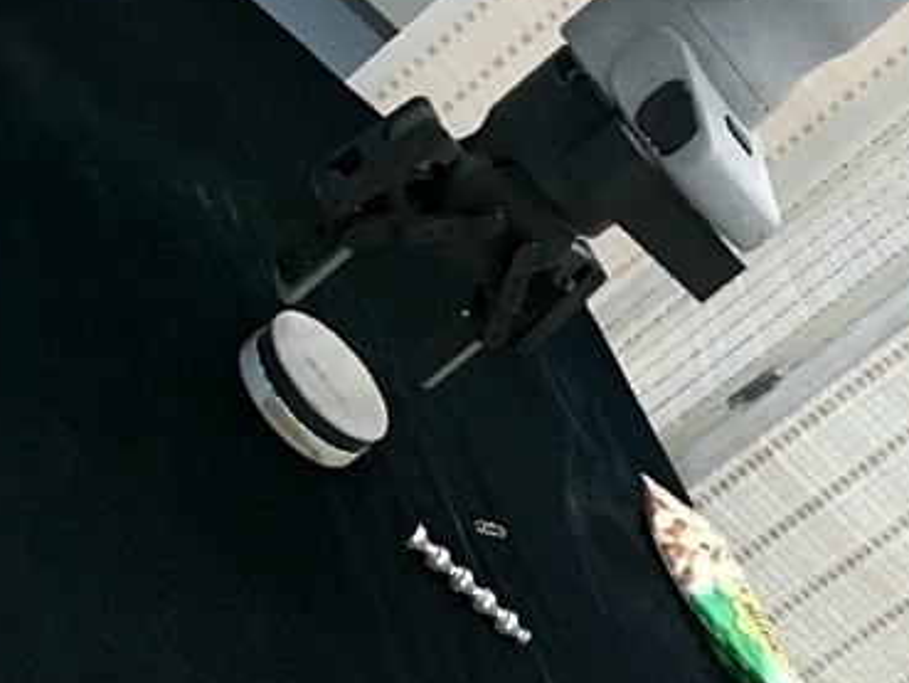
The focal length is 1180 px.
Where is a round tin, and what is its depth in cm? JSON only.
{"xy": [299, 415], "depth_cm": 51.3}
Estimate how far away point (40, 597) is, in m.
0.338
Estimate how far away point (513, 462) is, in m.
0.740
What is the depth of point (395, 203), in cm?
50.5
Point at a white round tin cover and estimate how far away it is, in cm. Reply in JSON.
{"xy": [306, 361], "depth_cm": 52.7}
